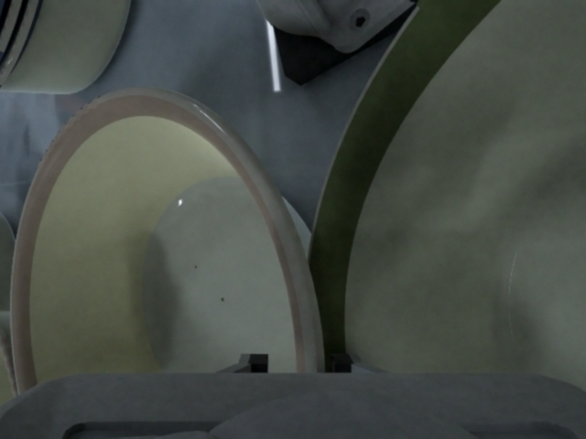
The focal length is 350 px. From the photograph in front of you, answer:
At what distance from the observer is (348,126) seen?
16.7cm

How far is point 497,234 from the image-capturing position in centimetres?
23.0

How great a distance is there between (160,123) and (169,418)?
0.718 feet

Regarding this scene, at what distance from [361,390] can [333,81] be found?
10.25 inches

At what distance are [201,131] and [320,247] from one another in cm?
10.2

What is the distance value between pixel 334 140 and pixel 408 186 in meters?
0.138

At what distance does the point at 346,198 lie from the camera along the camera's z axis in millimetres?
178

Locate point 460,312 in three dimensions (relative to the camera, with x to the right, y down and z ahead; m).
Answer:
(0.105, 0.059, 0.229)

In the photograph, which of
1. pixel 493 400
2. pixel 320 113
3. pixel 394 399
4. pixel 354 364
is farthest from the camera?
pixel 320 113

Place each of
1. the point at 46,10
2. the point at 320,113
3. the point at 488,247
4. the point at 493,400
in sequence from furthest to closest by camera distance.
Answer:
the point at 46,10 > the point at 320,113 > the point at 488,247 > the point at 493,400

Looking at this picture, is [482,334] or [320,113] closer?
[482,334]

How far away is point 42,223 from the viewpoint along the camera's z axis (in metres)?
0.348

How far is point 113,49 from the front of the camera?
473 millimetres

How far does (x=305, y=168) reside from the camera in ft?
1.070

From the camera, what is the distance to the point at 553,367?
0.225 meters

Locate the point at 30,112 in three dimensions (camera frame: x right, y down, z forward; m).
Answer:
(-0.487, -0.198, 0.636)

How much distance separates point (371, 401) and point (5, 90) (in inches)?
23.06

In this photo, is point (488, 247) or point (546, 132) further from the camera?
point (488, 247)

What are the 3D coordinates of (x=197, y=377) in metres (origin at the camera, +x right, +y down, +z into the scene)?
(-0.036, 0.060, 0.133)

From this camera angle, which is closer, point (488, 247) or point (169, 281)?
point (488, 247)

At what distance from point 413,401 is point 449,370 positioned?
0.391 feet

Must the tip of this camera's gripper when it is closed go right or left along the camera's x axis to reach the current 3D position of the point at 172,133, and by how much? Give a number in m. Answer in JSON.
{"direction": "left", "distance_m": 0.101}

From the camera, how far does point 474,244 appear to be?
0.739 ft

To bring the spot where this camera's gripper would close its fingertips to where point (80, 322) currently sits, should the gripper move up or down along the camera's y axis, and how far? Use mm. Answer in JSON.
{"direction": "down", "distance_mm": 35}

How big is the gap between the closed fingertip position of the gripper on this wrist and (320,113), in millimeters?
217

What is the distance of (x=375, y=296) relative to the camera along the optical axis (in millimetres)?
202

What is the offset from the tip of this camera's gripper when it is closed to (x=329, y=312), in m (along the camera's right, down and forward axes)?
(0.016, -0.030, 0.000)
